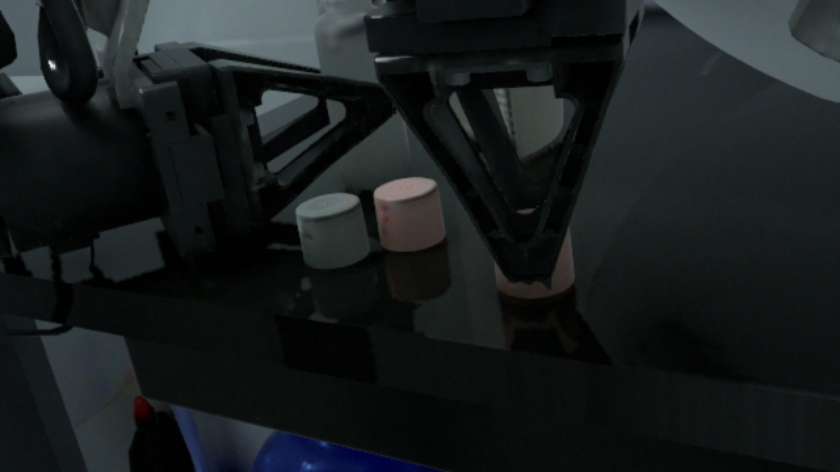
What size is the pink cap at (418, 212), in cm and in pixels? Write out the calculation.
True size ≈ 2.4 cm
Edges: (376, 220), (442, 209)
Size in the image = √((442 - 376)² + (220 - 209)²) = 67 px
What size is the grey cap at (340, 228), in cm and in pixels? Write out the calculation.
True size ≈ 2.3 cm
Edges: (300, 237), (364, 224)
Size in the image = √((364 - 300)² + (237 - 224)²) = 65 px
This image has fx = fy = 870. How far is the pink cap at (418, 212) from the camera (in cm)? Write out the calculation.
Distance = focal length × true size / size in the image = 870 × 2.4 / 67 = 31.2 cm
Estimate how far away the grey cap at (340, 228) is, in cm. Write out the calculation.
Distance = focal length × true size / size in the image = 870 × 2.3 / 65 = 30.8 cm
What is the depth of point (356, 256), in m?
0.308
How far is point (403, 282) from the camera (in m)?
0.289
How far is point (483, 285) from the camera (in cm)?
27.8
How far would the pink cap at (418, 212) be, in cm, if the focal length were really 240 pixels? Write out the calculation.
Distance = focal length × true size / size in the image = 240 × 2.4 / 67 = 8.6 cm
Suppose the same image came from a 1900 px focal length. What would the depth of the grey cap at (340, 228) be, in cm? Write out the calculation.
Distance = focal length × true size / size in the image = 1900 × 2.3 / 65 = 67.2 cm
